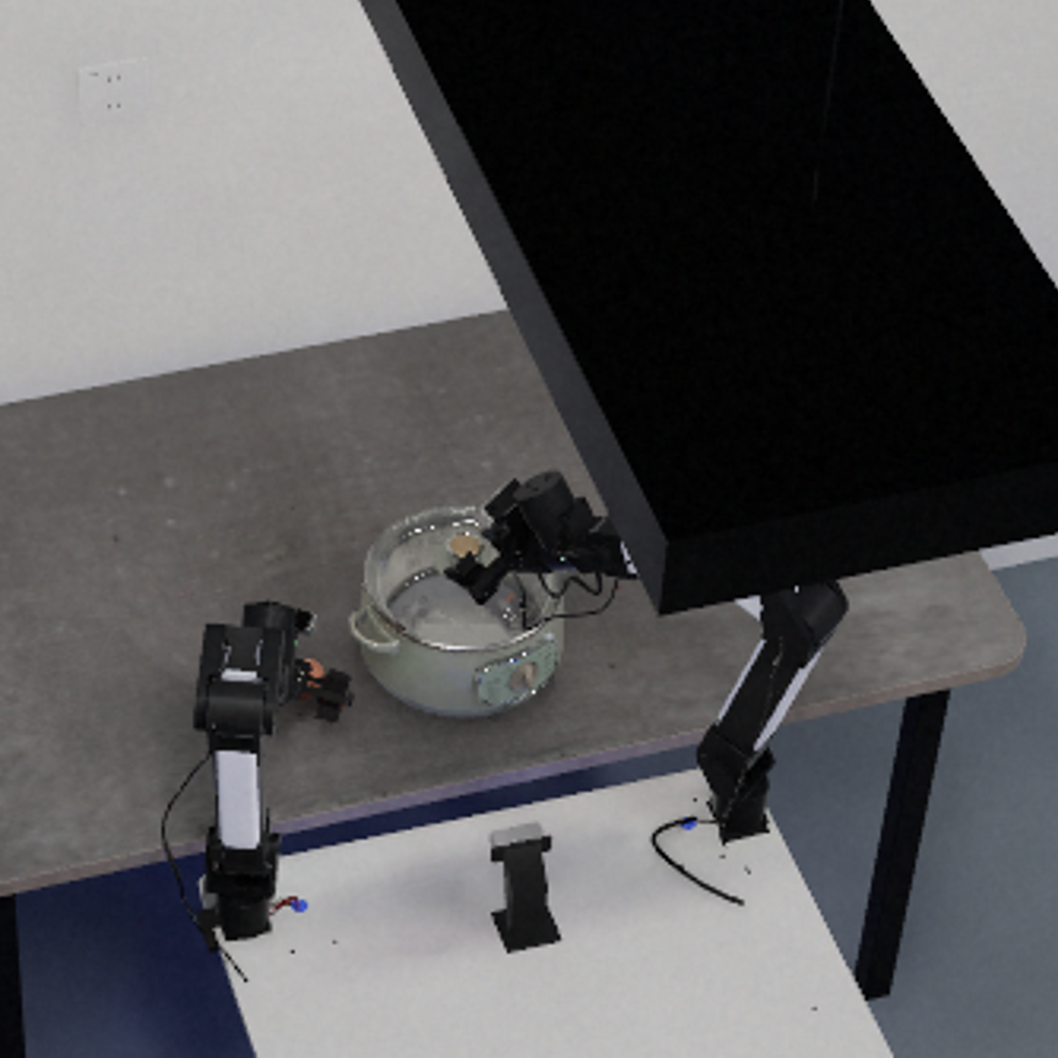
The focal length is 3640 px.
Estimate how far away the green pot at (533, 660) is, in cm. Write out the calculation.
Real size ≈ 23.2 cm
Edge pixels: (361, 644), (550, 674)
Size in the image = √((550 − 361)² + (674 − 644)²) = 191 px
Depth = focal length × real size ÷ size in the image = 3640 × 23.2 ÷ 191 = 442.1 cm
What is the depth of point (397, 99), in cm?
461.2
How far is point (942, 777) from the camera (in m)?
5.29
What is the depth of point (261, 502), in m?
4.64
